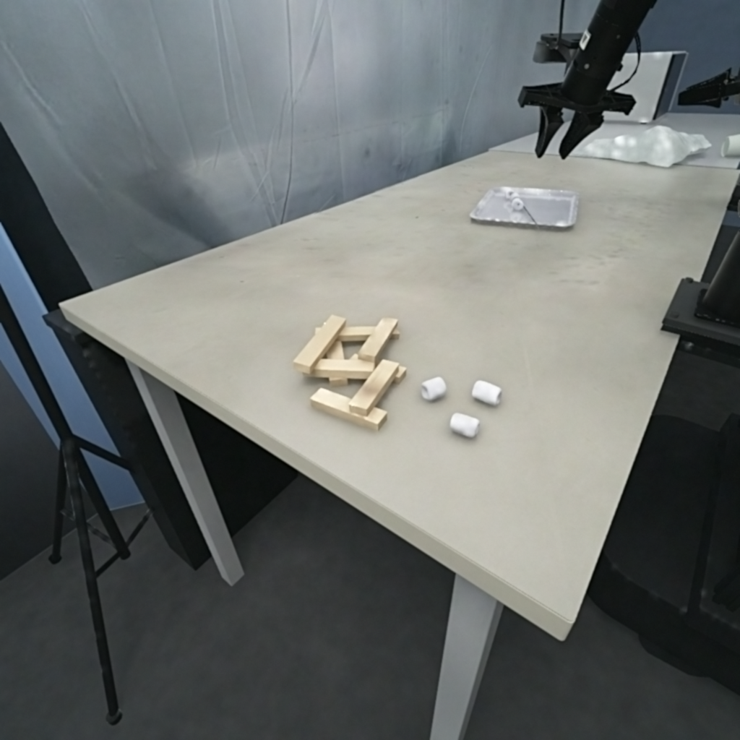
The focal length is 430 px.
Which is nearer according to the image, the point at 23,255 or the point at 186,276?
the point at 186,276

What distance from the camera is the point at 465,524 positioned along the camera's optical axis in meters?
0.293

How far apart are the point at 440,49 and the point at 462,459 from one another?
136.7cm

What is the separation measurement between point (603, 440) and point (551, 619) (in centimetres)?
16.0

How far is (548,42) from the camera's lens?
0.593 m

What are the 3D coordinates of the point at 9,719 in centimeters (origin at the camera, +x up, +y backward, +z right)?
(-67.1, -82.0, -69.2)

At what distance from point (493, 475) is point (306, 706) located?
782 millimetres

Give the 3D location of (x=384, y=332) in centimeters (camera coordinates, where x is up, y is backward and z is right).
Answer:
(4.0, -46.2, 1.5)

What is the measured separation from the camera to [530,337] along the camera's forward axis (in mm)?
485

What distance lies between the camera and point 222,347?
49.0 cm

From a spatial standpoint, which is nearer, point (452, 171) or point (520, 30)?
point (452, 171)

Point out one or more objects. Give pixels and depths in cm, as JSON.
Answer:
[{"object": "white bag", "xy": [638, 147], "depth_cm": 121.2}]

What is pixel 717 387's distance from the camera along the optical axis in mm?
1552

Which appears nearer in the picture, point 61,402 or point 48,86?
point 48,86

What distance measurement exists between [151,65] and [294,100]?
0.313 m

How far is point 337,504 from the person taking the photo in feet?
3.919

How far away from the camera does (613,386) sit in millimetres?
409

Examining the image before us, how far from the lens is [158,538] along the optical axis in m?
1.128
